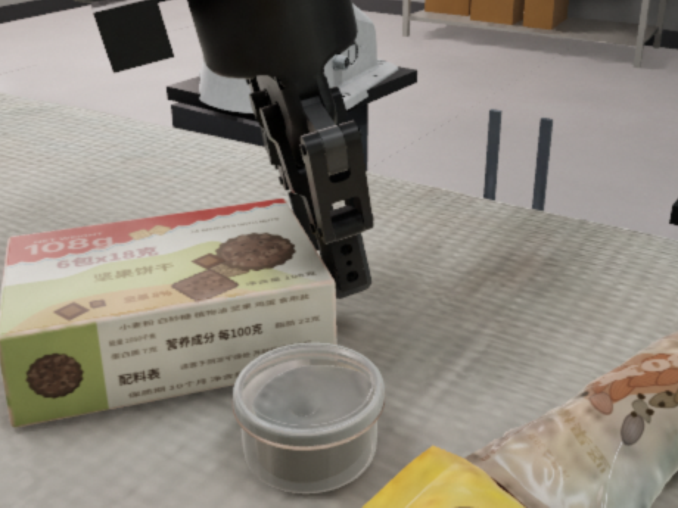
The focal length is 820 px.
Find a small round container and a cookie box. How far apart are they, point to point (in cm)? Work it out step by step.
Small round container: pixel (263, 463), depth ≈ 32.6 cm
Cookie box: pixel (220, 305), depth ≈ 37.3 cm
Offset in the image plane ≈ 6.2 cm
Depth offset = 37.3 - 32.6 = 4.7 cm
Distance = sqrt(offset in the image plane^2 + depth offset^2) = sqrt(6.2^2 + 4.7^2) = 7.8 cm
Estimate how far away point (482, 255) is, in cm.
52.3
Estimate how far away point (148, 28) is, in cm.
32.9
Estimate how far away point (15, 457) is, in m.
0.35
